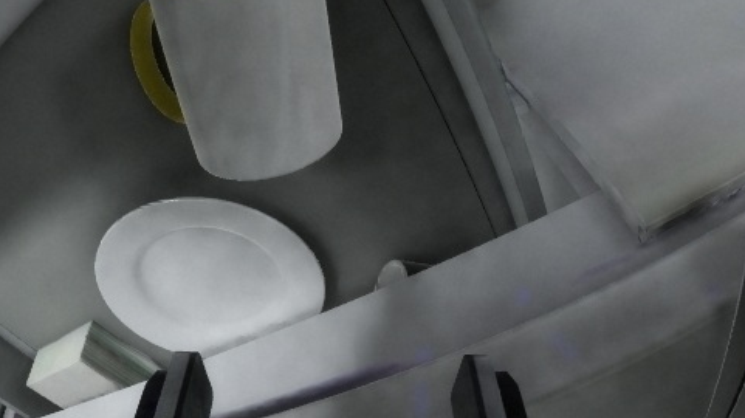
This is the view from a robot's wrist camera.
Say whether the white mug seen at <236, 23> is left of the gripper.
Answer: yes
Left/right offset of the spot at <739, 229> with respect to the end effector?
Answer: Roughly 168 mm to the right.
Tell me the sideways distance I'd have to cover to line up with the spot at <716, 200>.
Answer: Probably 190 mm to the right.
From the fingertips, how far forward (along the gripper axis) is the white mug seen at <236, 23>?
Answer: 106 mm forward.
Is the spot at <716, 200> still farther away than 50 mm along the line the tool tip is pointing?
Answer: yes
